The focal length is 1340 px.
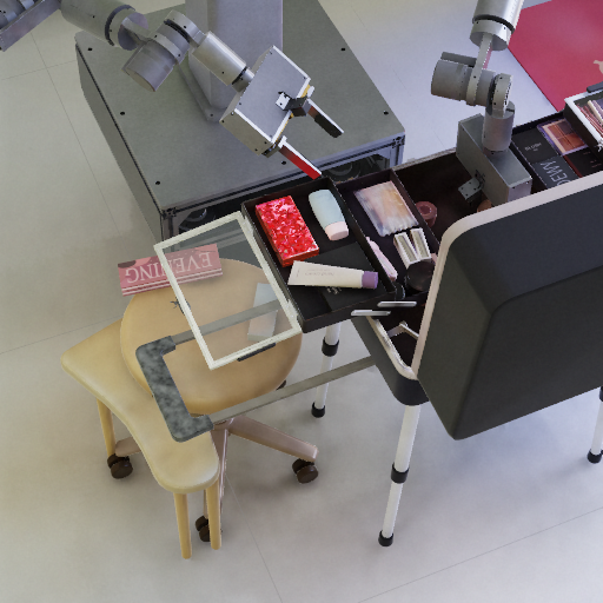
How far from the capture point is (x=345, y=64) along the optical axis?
2.758 metres

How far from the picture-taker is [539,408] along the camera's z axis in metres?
2.010

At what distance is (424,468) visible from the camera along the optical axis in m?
2.673

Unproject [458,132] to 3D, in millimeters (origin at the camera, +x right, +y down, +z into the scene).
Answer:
(264, -284, 2255)

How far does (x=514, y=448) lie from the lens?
2.705m

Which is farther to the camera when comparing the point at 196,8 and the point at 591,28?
the point at 591,28

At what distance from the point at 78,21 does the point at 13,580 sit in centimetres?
104.8

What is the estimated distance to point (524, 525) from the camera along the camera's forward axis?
2.600 meters

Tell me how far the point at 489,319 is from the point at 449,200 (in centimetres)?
73.0

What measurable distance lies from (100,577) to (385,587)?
0.534m

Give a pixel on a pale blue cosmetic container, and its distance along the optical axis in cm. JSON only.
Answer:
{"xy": [330, 216], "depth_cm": 216.8}

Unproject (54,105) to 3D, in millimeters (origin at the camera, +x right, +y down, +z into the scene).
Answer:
(-599, -476, 3261)

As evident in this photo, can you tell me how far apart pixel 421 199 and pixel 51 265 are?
0.960 meters

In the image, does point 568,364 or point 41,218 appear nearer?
point 568,364

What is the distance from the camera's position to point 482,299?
168.5cm

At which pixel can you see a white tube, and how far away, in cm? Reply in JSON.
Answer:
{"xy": [313, 273], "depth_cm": 208.9}

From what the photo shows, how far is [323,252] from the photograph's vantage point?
2152 mm

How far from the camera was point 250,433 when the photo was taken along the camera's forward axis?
8.535 feet

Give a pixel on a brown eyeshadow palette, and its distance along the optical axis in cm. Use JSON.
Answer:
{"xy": [557, 128], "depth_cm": 234.4}

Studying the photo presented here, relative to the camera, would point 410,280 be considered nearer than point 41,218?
Yes
